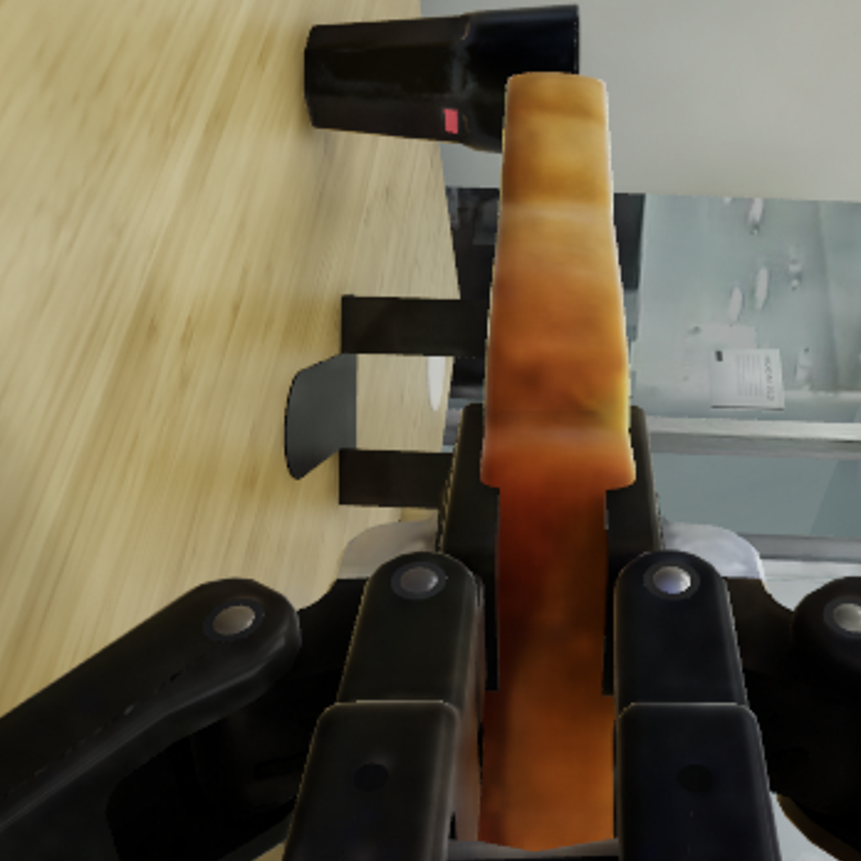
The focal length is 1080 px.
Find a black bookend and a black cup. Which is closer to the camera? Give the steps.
Black bookend: at (454, 327), depth ~ 60.0 cm
Black cup: at (382, 75), depth ~ 51.4 cm
Depths: 51.4 < 60.0
Answer: black cup
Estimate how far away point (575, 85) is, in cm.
21.7
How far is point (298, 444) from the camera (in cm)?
52.0
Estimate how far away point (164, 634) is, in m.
0.108
